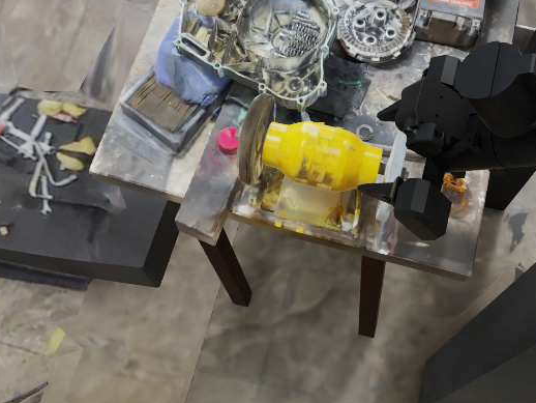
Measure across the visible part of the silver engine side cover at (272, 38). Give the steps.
Actual size ≈ 23.2 cm
Edge pixels: (179, 25), (330, 47)
Size in pixels = √((330 - 179)² + (47 - 25)²) = 153 px
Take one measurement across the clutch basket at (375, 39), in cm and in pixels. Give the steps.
Actual size ≈ 11.6 cm
Edge pixels: (338, 24), (409, 36)
Size in pixels = √((409 - 338)² + (36 - 24)²) = 72 px
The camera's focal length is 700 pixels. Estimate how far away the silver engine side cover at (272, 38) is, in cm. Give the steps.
Distance = focal length × actual size / size in pixels = 700 × 23.2 / 153 = 106.1 cm
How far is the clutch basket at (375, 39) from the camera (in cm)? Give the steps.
Distance = focal length × actual size / size in pixels = 700 × 11.6 / 72 = 112.8 cm
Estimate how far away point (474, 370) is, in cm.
128.8
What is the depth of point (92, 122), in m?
2.371
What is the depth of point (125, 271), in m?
2.177
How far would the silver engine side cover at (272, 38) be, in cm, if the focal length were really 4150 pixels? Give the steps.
Distance = focal length × actual size / size in pixels = 4150 × 23.2 / 153 = 629.3 cm
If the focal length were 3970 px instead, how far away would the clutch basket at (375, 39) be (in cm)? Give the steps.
Distance = focal length × actual size / size in pixels = 3970 × 11.6 / 72 = 639.6 cm
